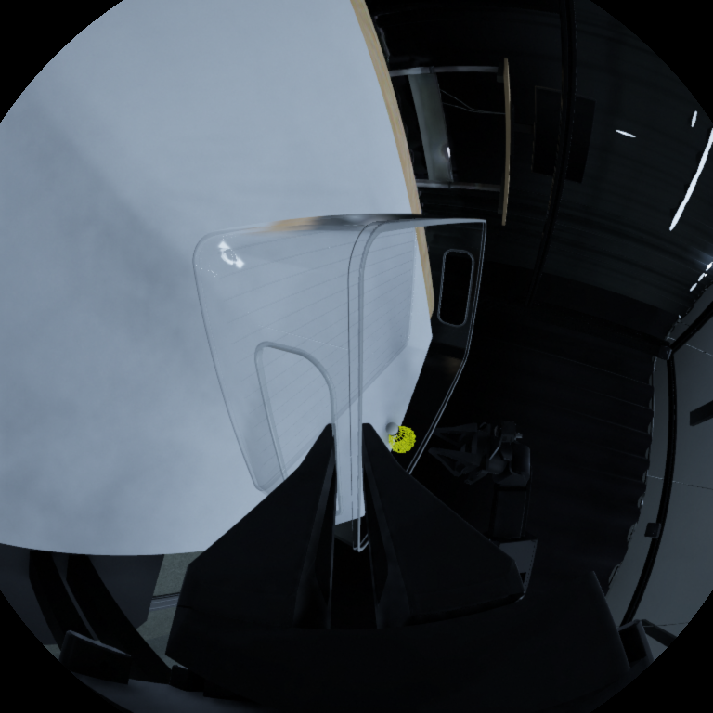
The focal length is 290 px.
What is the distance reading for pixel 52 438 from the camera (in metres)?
0.081

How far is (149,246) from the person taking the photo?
0.371 ft

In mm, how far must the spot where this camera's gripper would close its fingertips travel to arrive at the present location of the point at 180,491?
143

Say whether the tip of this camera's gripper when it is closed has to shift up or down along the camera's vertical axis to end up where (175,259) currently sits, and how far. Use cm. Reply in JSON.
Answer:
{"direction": "up", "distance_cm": 8.1}

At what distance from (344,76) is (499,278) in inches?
67.91

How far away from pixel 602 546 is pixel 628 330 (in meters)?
1.226

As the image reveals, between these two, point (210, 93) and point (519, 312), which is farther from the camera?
point (519, 312)

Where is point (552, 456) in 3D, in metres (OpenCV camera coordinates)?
(1.100, 0.559, 1.324)

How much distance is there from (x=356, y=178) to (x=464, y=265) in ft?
5.379

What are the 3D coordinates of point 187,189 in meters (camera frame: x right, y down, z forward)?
(-0.090, -0.088, 0.120)

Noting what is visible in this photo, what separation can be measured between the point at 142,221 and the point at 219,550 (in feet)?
0.468

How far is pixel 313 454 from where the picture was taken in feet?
0.258

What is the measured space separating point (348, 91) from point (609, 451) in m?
1.941

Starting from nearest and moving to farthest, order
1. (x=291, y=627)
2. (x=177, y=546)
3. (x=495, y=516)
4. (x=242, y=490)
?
(x=291, y=627) → (x=177, y=546) → (x=242, y=490) → (x=495, y=516)

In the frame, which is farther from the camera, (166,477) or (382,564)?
(166,477)

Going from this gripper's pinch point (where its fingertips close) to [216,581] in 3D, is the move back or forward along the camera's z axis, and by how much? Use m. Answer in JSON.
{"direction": "back", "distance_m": 0.077}

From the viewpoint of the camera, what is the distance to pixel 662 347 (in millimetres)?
952

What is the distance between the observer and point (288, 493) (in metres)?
0.059

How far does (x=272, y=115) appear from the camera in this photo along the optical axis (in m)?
0.146

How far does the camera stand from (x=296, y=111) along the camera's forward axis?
162mm

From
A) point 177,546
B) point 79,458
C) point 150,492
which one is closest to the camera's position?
point 79,458

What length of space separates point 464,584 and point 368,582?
6.150 ft

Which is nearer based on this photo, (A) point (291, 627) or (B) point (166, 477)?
(A) point (291, 627)

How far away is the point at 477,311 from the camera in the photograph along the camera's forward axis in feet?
6.099

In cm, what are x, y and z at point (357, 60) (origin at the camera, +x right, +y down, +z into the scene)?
(0.1, -30.1, 19.0)

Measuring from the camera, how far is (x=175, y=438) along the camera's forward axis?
15.3 cm

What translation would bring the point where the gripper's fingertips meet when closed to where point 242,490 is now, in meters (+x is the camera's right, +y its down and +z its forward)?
(-0.095, 0.086, 0.114)
